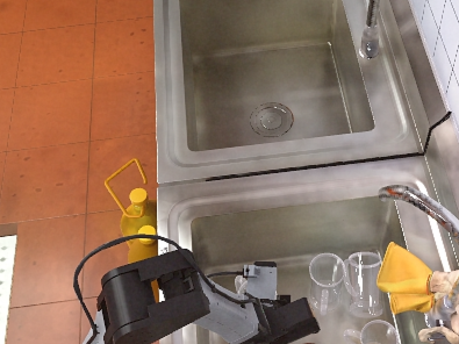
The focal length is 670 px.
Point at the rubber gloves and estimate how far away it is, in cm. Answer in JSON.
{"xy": [409, 281], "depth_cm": 123.3}
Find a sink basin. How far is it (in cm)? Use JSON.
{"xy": [285, 219], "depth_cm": 139.8}
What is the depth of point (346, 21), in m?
1.67
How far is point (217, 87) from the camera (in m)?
1.87
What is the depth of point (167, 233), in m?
1.32
